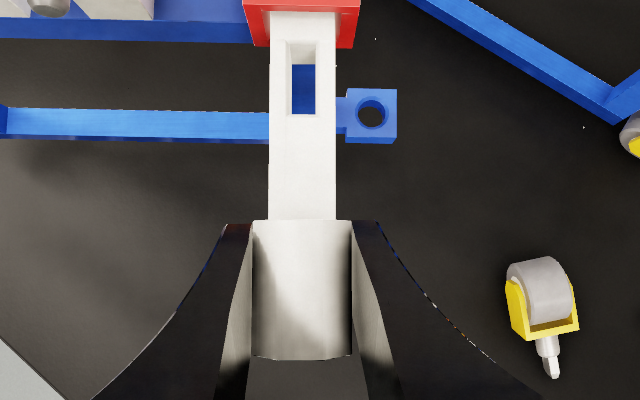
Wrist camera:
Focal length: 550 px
Whether the caster wheel at (537, 309) is to the gripper's right. Answer: Yes
Compute the distance along the gripper's forward axis from the finger tips to the caster wheel at (537, 309). In millimeters, please. Answer: 125 millimetres
